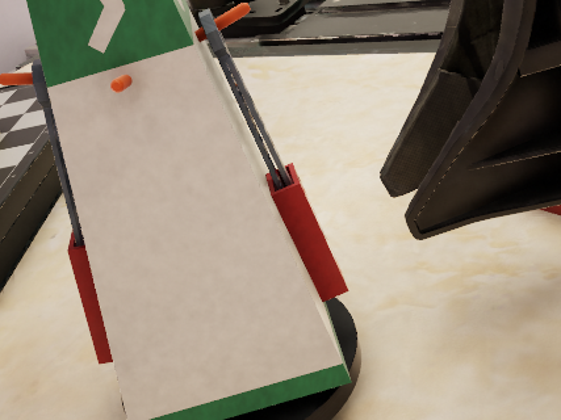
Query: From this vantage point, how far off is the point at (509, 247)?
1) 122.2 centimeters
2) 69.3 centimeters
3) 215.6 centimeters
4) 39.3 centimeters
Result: 4)
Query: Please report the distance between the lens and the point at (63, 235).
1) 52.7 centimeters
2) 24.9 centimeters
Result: 1)
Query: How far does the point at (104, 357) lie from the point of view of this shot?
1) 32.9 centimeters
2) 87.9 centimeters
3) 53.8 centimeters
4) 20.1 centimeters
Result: 1)
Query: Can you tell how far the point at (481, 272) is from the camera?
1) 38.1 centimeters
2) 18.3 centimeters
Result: 1)
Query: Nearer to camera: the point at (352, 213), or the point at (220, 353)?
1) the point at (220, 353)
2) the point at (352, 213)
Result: 1)
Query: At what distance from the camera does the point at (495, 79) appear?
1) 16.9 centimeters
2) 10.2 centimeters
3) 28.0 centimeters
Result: 3)
